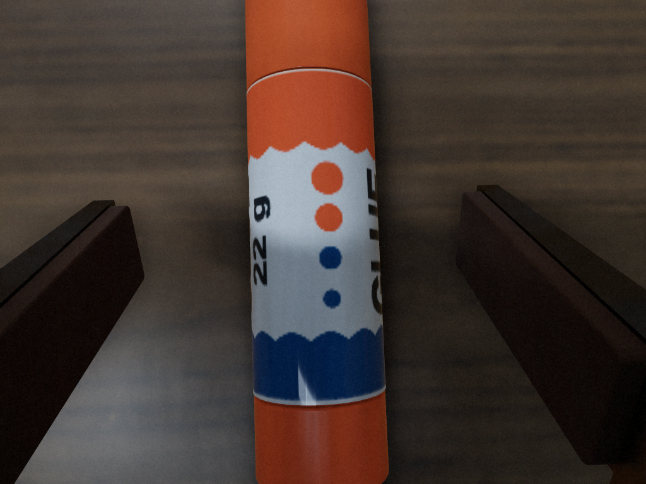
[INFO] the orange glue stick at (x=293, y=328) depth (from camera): 85 millimeters
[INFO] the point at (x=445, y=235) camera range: 114 millimeters
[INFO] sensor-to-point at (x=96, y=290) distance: 69 millimeters
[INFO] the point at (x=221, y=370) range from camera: 110 millimeters
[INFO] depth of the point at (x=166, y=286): 112 millimeters
